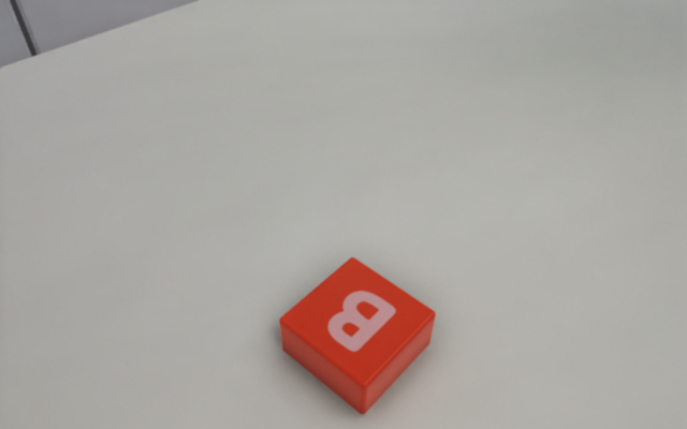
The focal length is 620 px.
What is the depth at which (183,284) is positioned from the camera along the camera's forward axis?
18.7 cm

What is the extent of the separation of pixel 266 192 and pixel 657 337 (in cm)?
13.0

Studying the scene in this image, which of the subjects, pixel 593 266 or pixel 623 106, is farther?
pixel 623 106

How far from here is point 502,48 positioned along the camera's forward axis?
0.941ft

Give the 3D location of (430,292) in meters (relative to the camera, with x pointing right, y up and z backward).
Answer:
(0.026, -0.023, -0.186)

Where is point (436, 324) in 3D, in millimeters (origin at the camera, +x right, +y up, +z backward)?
(27, -32, -178)

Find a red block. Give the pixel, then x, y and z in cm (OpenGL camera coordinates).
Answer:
(361, 358), at (0.4, -3.5, -15.2)

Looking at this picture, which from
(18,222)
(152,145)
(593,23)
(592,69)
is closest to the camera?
(18,222)

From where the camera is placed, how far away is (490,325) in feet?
0.583

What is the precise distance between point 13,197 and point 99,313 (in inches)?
2.53

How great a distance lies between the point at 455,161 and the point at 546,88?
0.066 metres

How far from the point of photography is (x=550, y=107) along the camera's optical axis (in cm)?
25.4

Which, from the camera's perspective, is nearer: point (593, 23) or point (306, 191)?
point (306, 191)

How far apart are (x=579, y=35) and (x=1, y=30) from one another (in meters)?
0.270

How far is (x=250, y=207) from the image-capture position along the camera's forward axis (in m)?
0.211

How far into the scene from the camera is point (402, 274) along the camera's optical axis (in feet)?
0.626

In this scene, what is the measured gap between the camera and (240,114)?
0.815 feet

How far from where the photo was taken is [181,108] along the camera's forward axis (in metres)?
0.251
